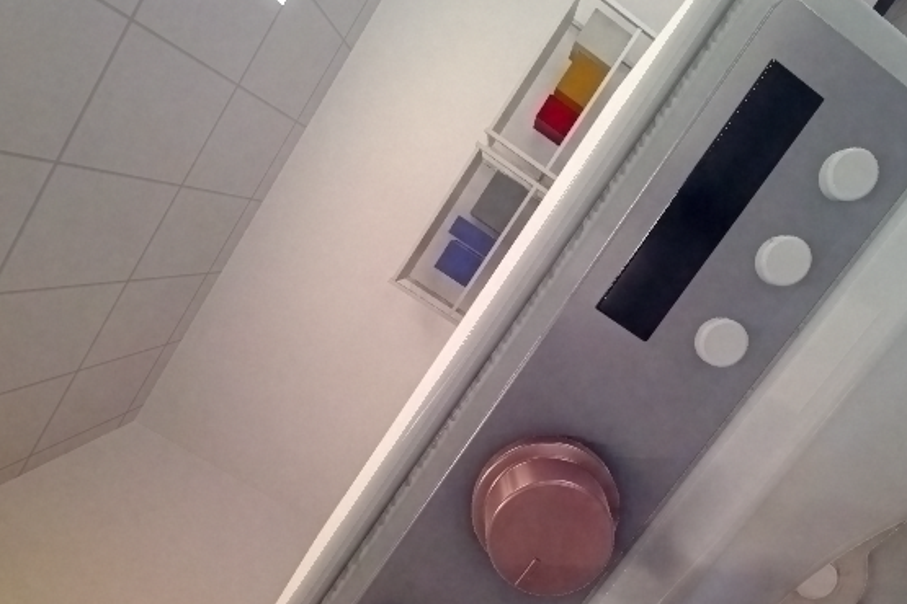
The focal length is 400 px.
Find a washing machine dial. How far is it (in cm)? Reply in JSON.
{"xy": [574, 500], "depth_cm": 11.8}
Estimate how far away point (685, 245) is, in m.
0.126
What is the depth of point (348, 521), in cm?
14.0
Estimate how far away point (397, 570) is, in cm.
14.1
